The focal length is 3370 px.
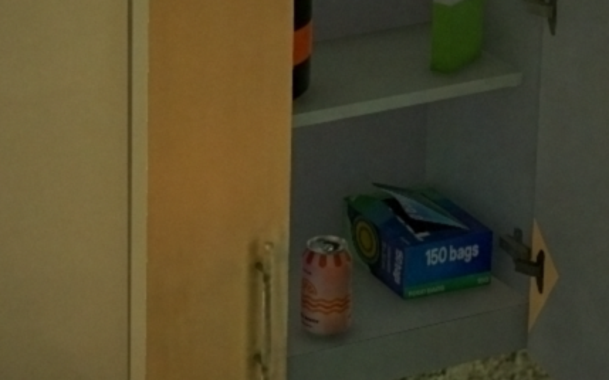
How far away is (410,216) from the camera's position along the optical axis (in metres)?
4.522

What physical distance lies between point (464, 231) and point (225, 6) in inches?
24.14

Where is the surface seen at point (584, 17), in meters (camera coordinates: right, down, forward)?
(0.351, -0.216, 4.232)

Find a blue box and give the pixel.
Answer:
(409, 258)

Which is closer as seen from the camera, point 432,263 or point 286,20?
point 286,20

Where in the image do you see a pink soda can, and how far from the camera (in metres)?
[320, 288], 4.368 metres

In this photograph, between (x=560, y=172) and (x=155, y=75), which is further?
(x=560, y=172)

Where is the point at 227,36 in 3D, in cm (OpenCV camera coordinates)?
(-9.3, -18.7, 410.4)

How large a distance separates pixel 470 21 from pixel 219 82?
0.466m

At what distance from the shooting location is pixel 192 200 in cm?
416.1

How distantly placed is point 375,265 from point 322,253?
23.7cm

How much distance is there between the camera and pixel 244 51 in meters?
4.124

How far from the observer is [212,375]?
4.269 meters

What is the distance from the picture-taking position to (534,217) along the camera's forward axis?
4458 mm

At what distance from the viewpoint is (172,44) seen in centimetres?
406.7

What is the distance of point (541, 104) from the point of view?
14.413 ft

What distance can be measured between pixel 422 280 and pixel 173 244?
47.6 cm

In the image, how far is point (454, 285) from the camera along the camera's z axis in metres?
4.545
